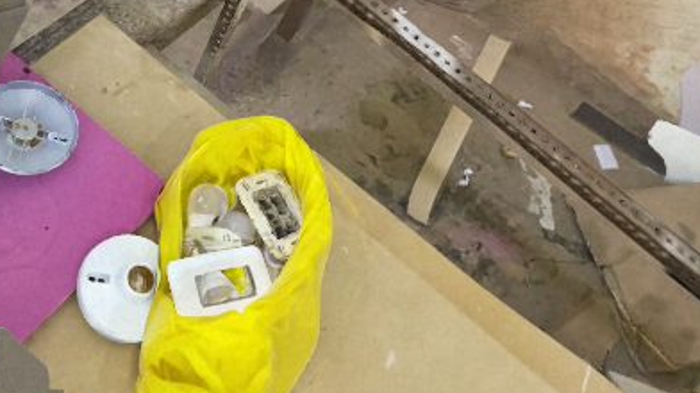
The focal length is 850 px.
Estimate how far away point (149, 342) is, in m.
0.81
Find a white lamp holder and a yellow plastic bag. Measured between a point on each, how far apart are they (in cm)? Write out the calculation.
White lamp holder: at (127, 315), depth ≈ 86.8 cm
Yellow plastic bag: at (202, 365), depth ≈ 75.5 cm
Difference across the image ≈ 8.3 cm
Depth difference = 86.8 - 75.5 = 11.3 cm
Straight-line distance = sqrt(difference across the image^2 + depth difference^2) = sqrt(8.3^2 + 11.3^2) = 14.0 cm
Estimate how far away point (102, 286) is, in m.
0.87
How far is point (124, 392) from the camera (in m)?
0.85
